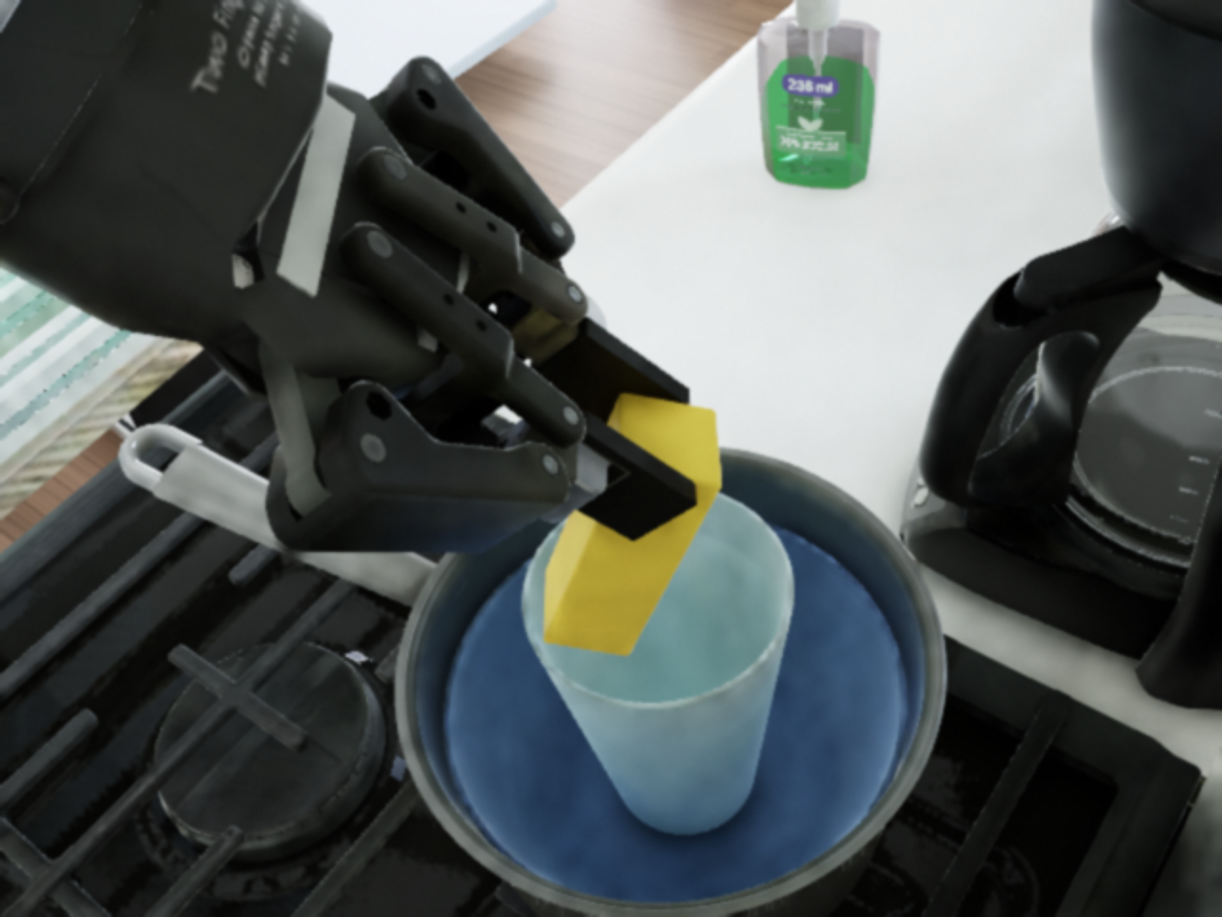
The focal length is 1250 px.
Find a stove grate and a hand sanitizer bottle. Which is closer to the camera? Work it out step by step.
Stove grate: at (1148, 788), depth: about 48.9 cm
Hand sanitizer bottle: at (837, 138), depth: about 77.5 cm
Compare the depths: 48.9 < 77.5
Answer: stove grate
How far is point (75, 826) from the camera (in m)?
0.60
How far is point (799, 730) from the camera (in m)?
0.51
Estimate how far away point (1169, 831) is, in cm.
48.0
